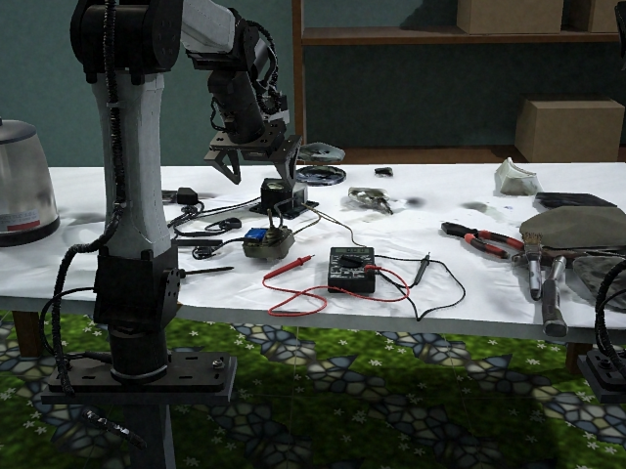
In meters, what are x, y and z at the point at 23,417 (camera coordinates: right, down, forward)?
(-0.625, 0.397, 1.556)

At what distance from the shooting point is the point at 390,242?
1.23 meters

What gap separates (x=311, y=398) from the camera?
5.588 feet

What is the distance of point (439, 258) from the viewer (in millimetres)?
1168

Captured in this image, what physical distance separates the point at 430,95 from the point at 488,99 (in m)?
0.22

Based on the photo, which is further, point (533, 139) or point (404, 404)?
point (533, 139)

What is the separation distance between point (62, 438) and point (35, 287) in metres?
0.55

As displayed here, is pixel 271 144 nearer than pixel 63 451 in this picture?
Yes

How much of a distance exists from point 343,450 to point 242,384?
0.33 m

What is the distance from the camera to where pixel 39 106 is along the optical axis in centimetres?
277.1

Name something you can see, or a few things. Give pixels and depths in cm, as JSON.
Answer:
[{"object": "black digital multimeter", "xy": [353, 277], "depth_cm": 105.3}, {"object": "red handled pliers", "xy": [462, 230], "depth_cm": 124.7}, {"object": "paintbrush", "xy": [532, 252], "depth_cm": 111.4}]

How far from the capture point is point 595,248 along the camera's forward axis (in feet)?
3.85

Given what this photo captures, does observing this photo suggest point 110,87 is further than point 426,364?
No

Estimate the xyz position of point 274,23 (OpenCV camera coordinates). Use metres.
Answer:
(-0.141, -0.772, 2.633)

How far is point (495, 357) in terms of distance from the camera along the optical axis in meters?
1.86

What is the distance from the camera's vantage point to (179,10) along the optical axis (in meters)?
0.75

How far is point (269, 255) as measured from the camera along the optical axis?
114.3cm

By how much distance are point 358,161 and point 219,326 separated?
92.1cm
